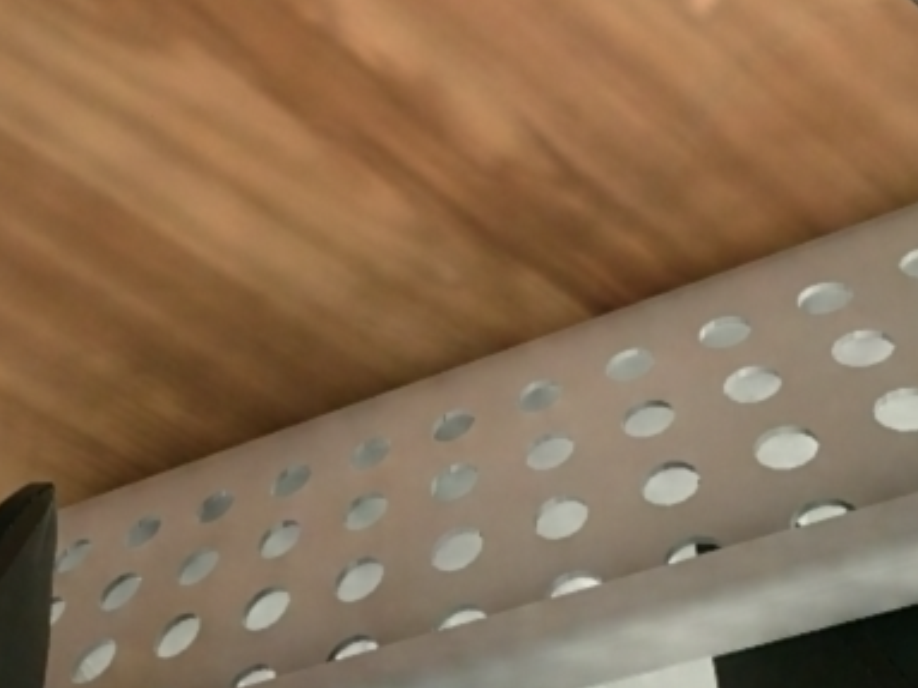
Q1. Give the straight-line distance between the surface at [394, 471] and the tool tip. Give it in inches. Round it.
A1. 1 in

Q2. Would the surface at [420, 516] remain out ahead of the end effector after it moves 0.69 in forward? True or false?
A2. False

